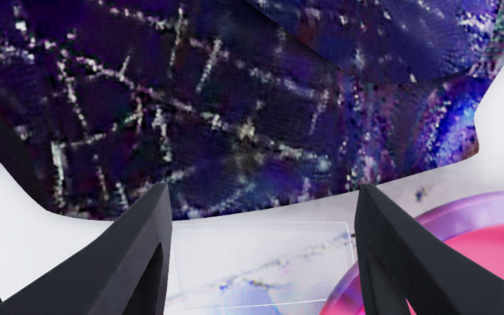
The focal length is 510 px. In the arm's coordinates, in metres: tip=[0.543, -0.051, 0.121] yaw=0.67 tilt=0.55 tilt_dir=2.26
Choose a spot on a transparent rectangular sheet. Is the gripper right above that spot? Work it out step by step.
Transparent rectangular sheet: at (233, 262)
Going straight down, the gripper lands at: (261, 158)
Error right in the picture ≈ -0.013 m
Error up in the picture ≈ -0.051 m
Picture right, in the arm's axes = (cos(yaw), sin(yaw)) = (cos(0.67), sin(0.67)) = (0.784, 0.621)
Picture up, in the arm's axes = (-sin(yaw), cos(yaw)) = (-0.621, 0.784)
Move = error right * picture right + error up * picture up = -0.013 * (0.784, 0.621) + (-0.051) * (-0.621, 0.784) = (0.021, -0.048) m
New position = tip + move = (0.543, -0.051) + (0.021, -0.048) = (0.564, -0.099) m
Distance to move = sqrt(0.021^2 + (-0.048)^2) = 0.052 m
Lined up (within 0.02 m)? 0.052 >= 0.02, so no
